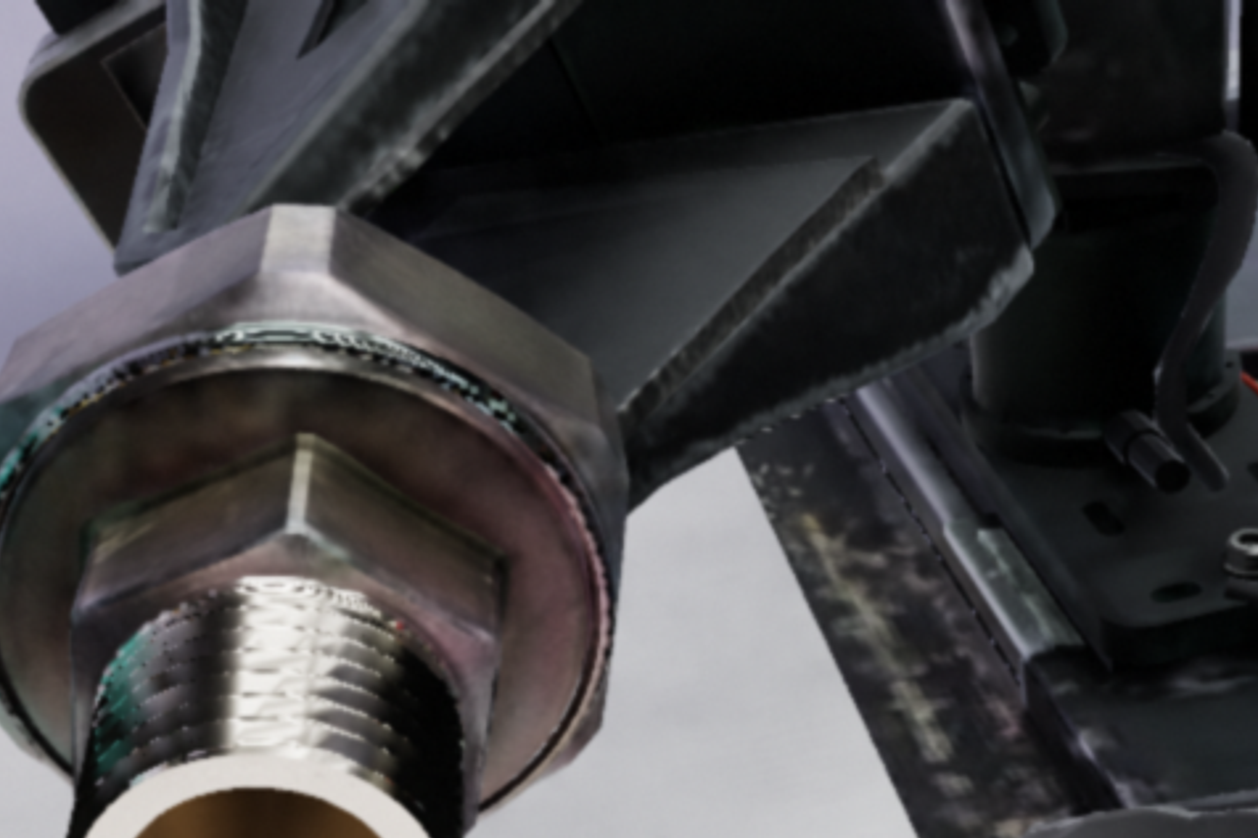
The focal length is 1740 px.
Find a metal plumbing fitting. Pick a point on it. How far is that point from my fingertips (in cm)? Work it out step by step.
Where the fingertips would meet: at (435, 798), depth ≈ 10.9 cm
Metal plumbing fitting: at (326, 445), depth ≈ 9.7 cm
Forward = object depth − fingertip depth = 9.7 − 10.9 = -1.2 cm
Right of the fingertips ≈ -0.6 cm
Down from the fingertips ≈ -2.1 cm
Distance = √(forward² + right² + down²) = √((-1.2)² + (-0.6)² + (-2.1)²) = 2.5 cm
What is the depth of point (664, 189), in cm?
17.0
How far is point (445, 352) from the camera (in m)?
0.097
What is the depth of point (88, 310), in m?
0.106
